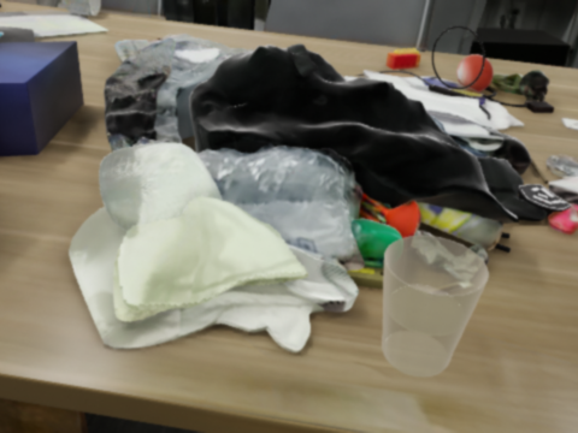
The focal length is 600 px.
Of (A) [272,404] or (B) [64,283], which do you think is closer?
(A) [272,404]

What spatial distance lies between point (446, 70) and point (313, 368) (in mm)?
1022

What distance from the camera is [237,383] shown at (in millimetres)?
520

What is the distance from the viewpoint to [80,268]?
62.7 centimetres

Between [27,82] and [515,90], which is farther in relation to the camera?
[515,90]

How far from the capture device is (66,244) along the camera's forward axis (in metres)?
0.68

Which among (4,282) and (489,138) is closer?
(4,282)

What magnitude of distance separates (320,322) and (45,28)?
1.15m

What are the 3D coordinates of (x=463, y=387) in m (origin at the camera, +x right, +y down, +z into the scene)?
(0.155, 0.153, 0.530)

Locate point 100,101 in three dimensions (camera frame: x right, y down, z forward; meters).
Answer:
(-0.329, -0.201, 1.061)

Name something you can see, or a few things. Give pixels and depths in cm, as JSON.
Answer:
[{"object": "black clothing", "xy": [252, 106], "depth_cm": 79.6}]

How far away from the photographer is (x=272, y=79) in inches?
31.70

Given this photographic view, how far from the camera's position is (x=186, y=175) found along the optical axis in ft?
2.11

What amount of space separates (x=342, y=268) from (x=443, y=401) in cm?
17.1

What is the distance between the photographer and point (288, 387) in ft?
1.70

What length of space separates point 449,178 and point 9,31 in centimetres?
101.1

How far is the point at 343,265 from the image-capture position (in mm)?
648

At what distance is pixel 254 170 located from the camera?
0.69m
